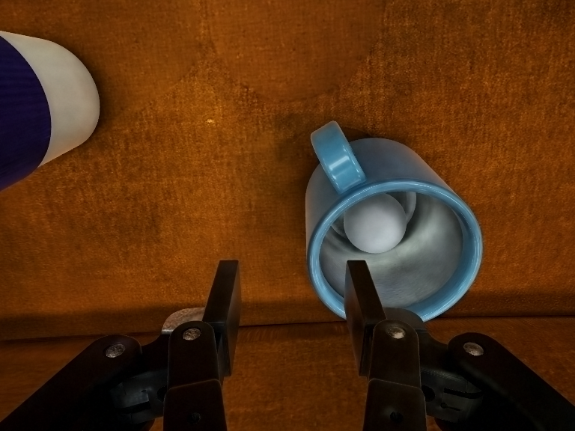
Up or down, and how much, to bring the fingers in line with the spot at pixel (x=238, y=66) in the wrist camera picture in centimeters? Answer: 7.1 centimeters up
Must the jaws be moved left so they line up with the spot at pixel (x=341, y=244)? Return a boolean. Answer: false
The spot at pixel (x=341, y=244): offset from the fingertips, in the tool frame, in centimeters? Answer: 3.3 centimeters to the right; 3.7 centimeters down; 9.8 centimeters forward
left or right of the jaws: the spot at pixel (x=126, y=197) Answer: left
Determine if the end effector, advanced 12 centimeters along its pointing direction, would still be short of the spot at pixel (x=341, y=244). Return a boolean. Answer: false
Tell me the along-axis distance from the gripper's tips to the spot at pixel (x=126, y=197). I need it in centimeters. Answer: about 12.4 centimeters
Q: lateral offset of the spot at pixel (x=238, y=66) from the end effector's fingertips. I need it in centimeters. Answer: 3.2 centimeters to the left
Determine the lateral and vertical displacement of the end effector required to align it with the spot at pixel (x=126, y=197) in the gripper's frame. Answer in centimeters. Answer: 11.4 centimeters to the left; 1.4 centimeters down
